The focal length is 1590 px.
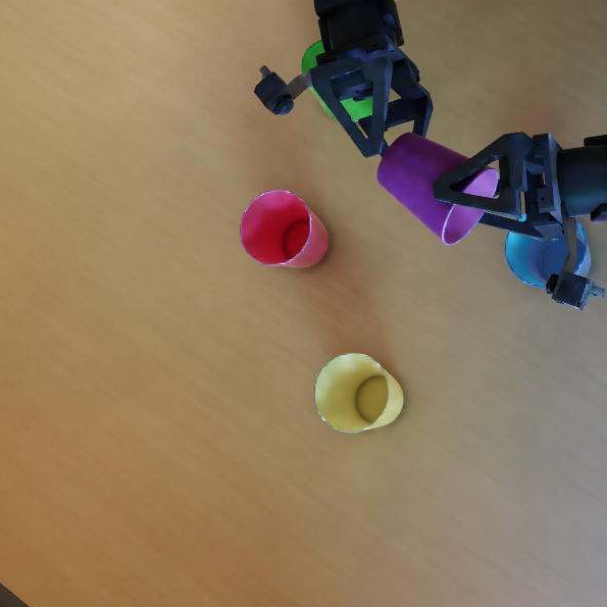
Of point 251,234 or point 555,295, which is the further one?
point 251,234

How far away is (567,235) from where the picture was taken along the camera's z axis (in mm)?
1294

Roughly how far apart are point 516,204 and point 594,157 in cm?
7.7

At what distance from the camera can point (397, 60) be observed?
1.391 metres

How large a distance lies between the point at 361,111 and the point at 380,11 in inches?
9.41

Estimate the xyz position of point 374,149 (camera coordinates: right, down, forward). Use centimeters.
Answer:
(6.0, -12.9, 132.5)

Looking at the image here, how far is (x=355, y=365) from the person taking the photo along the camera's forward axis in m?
1.547

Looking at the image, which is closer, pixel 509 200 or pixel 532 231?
pixel 509 200

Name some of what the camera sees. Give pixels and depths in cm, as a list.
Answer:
- yellow plastic cup (340, 383): 155.7 cm
- crimson plastic cup (281, 230): 163.5 cm

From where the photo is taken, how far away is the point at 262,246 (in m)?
1.603

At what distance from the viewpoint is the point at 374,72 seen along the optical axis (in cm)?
131.7

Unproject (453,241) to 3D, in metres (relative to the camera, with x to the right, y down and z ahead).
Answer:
(0.129, -0.053, 1.363)

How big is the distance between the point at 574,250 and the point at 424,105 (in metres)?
0.210

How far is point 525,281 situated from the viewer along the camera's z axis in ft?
4.791

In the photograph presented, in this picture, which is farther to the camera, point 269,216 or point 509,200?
point 269,216

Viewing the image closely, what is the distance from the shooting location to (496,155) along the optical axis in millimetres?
1284

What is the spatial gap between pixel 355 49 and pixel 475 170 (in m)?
0.152

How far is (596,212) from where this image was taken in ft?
4.251
